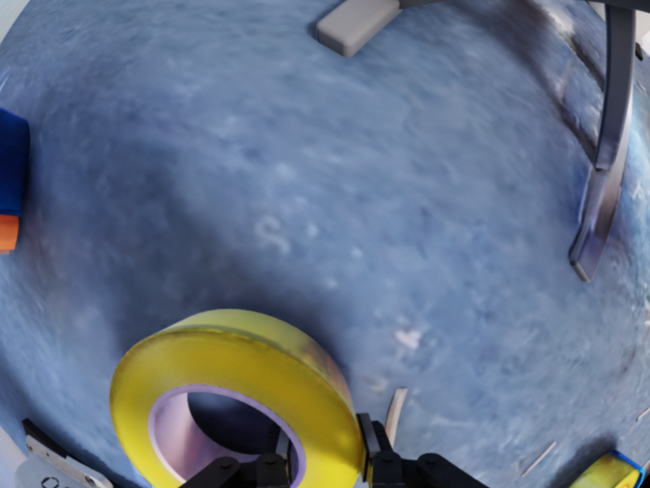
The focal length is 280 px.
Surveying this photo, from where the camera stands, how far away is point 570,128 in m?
0.156

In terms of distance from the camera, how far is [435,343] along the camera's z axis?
0.158m

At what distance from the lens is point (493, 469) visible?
0.153 m

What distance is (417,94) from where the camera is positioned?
159 mm

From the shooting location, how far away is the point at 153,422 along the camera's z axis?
10.4 cm

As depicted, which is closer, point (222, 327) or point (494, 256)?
point (222, 327)

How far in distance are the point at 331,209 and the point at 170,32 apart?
0.664 ft

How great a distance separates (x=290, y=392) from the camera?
107 millimetres

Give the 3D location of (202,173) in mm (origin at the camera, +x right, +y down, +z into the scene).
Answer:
(-76, -43, 159)

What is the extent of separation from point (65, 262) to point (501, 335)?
333 mm

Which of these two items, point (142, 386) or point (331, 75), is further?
point (331, 75)

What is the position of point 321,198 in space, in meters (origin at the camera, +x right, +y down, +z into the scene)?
(-0.002, -0.026, 0.158)

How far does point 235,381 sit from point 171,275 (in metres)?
0.089

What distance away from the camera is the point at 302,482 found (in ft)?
0.344

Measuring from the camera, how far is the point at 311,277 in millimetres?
159

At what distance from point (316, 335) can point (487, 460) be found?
0.601ft
